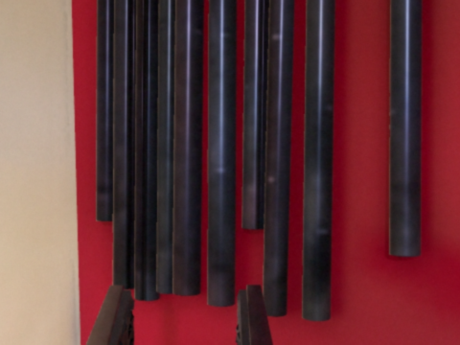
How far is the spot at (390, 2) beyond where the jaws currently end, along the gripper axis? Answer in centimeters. 8.1cm ahead.
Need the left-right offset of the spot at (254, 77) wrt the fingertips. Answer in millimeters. It comes to 23mm to the right.
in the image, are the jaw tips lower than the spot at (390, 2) Yes.
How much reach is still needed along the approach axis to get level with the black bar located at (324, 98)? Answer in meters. Roughly 0.082m.
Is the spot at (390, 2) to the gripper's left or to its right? My answer: right.
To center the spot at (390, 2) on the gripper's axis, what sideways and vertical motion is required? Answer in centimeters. Shift 7.0cm to the right and 8.0cm up.
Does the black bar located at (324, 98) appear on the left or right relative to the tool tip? Confirmed: right.
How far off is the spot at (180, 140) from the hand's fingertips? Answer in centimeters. 10.9cm away.
